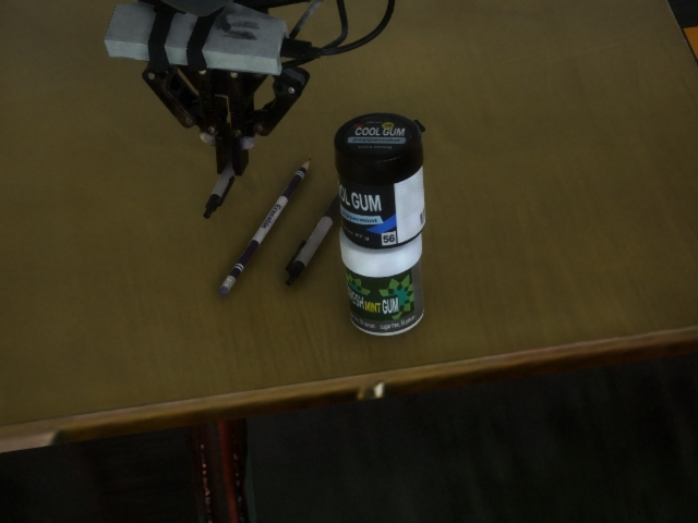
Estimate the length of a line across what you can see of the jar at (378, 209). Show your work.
True size ≈ 6.2 cm
Edge pixels: (340, 212), (424, 206)
Apparent size = sqrt((424 - 340)^2 + (212 - 206)^2) = 84 px
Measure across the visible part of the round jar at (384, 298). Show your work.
True size ≈ 5.6 cm
Edge pixels: (349, 301), (423, 295)
Apparent size = sqrt((423 - 349)^2 + (301 - 295)^2) = 74 px
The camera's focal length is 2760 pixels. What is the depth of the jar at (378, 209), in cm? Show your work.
Depth = focal length * true size / apparent size = 2760 * 6.2 / 84 = 203.7 cm
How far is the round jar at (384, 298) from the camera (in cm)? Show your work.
Depth = focal length * true size / apparent size = 2760 * 5.6 / 74 = 208.9 cm
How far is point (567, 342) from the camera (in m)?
2.05
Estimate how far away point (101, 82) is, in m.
2.38
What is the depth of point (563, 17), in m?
2.41
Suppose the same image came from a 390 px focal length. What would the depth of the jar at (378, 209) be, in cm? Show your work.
Depth = focal length * true size / apparent size = 390 * 6.2 / 84 = 28.8 cm
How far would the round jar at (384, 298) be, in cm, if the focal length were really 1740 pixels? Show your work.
Depth = focal length * true size / apparent size = 1740 * 5.6 / 74 = 131.7 cm
